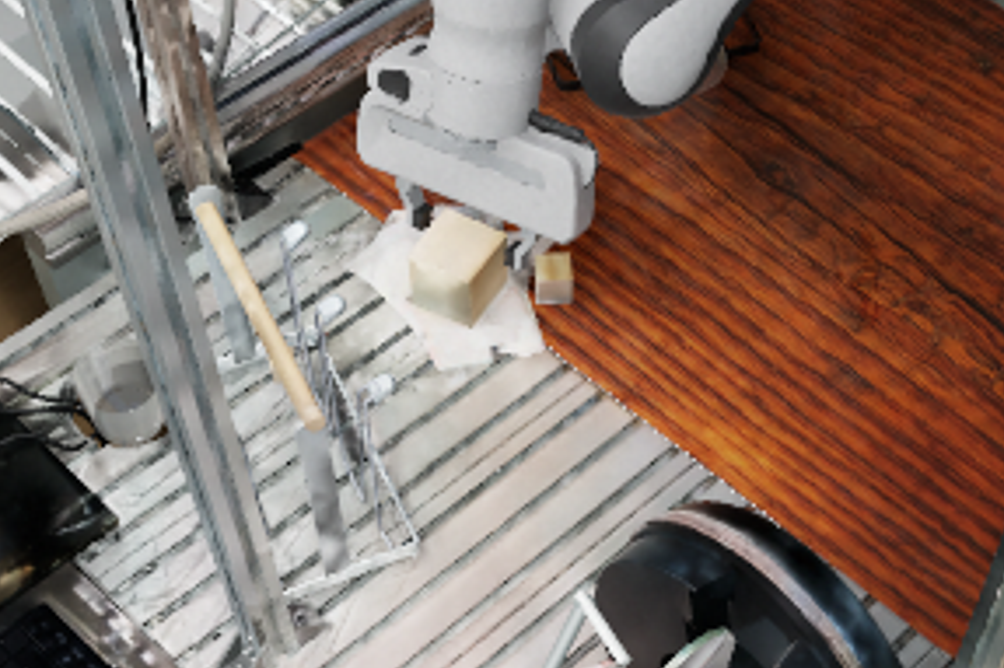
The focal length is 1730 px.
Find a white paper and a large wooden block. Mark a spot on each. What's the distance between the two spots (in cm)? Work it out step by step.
White paper: at (515, 309), depth ~ 144.7 cm
Large wooden block: at (449, 288), depth ~ 140.8 cm
Offset in the image plane ~ 5.3 cm
Depth offset = 144.7 - 140.8 = 3.9 cm
Total distance = sqrt(offset in the image plane**2 + depth offset**2) = sqrt(5.3**2 + 3.9**2) = 6.6 cm
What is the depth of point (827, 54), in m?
1.621
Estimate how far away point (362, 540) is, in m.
1.331
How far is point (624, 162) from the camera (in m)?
1.543
